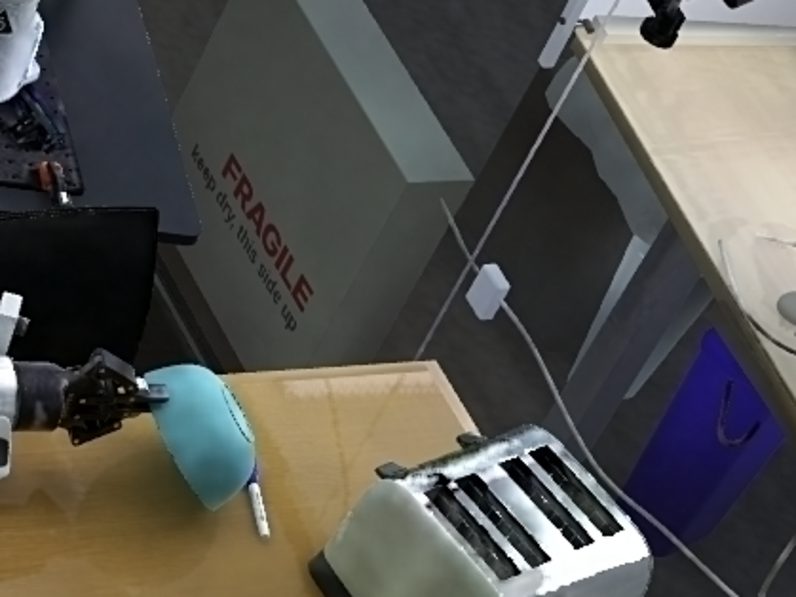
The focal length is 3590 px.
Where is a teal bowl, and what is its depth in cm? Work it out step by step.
Location: (217, 421)
Edge pixels: (173, 365), (236, 492)
Apparent span = √((236 - 173)² + (492 - 365)²) = 142 px
Real span ≈ 15.6 cm
Distance = focal length · real span / apparent span = 3590 · 15.6 / 142 = 394.4 cm
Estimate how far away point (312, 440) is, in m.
4.16
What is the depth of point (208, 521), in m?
3.99
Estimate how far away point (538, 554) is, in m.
3.91
